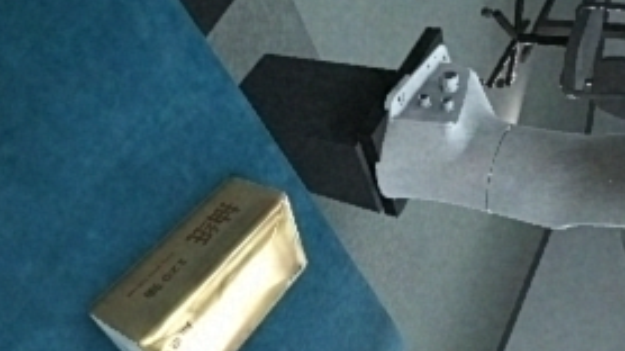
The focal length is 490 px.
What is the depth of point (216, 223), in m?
0.39
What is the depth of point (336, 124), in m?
0.64
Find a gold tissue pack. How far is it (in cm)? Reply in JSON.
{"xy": [192, 295], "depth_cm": 34.3}
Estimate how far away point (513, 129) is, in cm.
56.9
